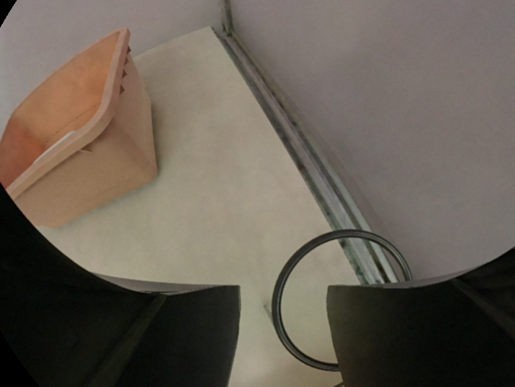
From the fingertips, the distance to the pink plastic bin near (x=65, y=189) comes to 26.4 cm.
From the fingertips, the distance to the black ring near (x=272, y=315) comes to 3.9 cm.
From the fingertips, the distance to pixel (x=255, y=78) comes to 40.0 cm.
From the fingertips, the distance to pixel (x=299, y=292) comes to 16.0 cm.
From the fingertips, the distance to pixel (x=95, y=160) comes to 21.1 cm.
